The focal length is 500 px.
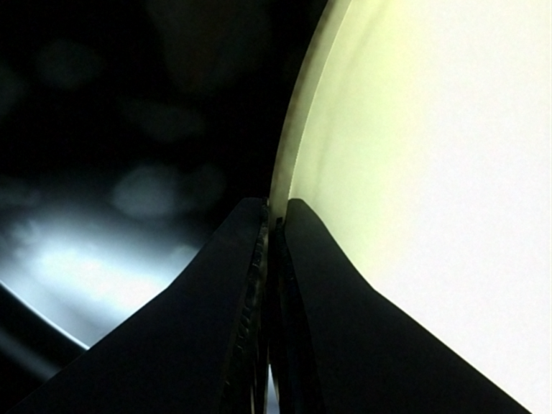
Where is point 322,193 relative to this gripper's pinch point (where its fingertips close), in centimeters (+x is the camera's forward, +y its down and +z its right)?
(0.7, -0.6, 0.9)

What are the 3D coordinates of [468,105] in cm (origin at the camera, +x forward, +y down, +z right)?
(9.7, -2.0, 3.7)

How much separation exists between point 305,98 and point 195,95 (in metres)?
0.05

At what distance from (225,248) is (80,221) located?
0.188 feet

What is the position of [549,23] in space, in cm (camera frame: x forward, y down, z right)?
(9.8, -3.6, 5.4)

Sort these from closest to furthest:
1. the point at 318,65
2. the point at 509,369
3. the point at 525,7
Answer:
the point at 318,65, the point at 525,7, the point at 509,369

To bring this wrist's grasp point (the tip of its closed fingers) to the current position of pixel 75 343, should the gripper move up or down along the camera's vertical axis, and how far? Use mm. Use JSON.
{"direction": "down", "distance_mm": 27}

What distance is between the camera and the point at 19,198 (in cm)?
9.9

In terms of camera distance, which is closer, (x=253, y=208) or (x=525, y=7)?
(x=253, y=208)

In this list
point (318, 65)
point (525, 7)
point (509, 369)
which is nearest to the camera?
point (318, 65)

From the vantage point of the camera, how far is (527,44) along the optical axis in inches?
3.85

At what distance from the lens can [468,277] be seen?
0.11 meters

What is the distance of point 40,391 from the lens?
3.3 cm

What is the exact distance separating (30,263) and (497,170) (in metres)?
0.10

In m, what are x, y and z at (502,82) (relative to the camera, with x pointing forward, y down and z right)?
(0.099, -0.025, 0.045)

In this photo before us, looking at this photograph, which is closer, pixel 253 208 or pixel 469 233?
pixel 253 208

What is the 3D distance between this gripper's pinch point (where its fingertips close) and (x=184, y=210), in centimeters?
3.2

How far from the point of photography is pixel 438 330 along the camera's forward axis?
0.378 ft

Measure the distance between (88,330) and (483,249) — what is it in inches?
3.56

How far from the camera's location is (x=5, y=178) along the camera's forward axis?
9.7cm

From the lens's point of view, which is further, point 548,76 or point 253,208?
point 548,76

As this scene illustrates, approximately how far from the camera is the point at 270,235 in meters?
0.07

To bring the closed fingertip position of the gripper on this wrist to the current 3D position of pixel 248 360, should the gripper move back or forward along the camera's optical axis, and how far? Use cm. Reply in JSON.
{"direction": "back", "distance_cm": 4.2}

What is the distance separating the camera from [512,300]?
12.1cm

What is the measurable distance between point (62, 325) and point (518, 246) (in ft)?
0.34

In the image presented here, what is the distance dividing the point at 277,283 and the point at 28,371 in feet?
0.21

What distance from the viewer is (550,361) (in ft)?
0.44
